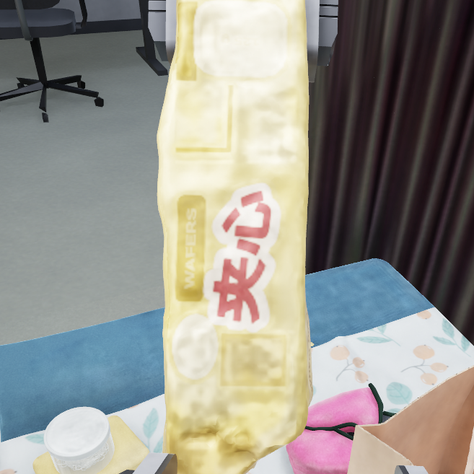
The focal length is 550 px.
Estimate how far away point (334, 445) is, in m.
0.552
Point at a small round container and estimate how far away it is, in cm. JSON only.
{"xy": [75, 471], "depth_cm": 53.3}
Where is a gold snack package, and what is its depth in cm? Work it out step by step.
Pixel: (254, 413)
Edge pixels: (157, 199), (307, 197)
Size in pixels = √((307 - 157)² + (199 - 197)²) = 150 px
Actual size ≈ 4.8 cm
Distance = focal length · actual size / size in pixels = 550 · 4.8 / 150 = 17.6 cm
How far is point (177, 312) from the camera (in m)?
0.172
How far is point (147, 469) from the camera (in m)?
0.132
